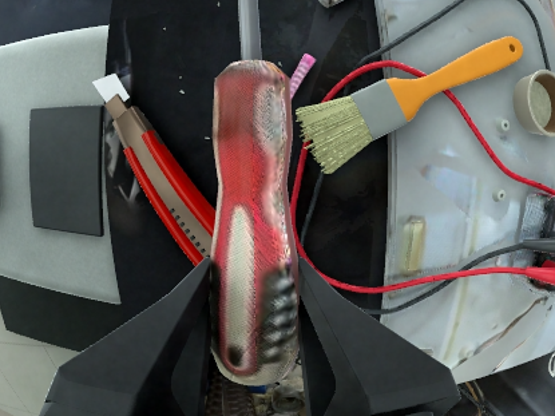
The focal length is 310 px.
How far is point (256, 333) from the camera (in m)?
0.097
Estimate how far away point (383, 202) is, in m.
0.213
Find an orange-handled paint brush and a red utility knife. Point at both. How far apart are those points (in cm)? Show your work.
Orange-handled paint brush: pixel (329, 133), depth ≈ 17.0 cm
Red utility knife: pixel (135, 138), depth ≈ 18.5 cm
Difference in the image plane ≈ 12.1 cm
Depth difference = 18.5 - 17.0 = 1.5 cm
Distance = sqrt(difference in the image plane^2 + depth difference^2) = sqrt(12.1^2 + 1.5^2) = 12.2 cm
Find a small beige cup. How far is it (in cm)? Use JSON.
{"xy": [551, 102], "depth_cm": 14.5}
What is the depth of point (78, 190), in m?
0.406
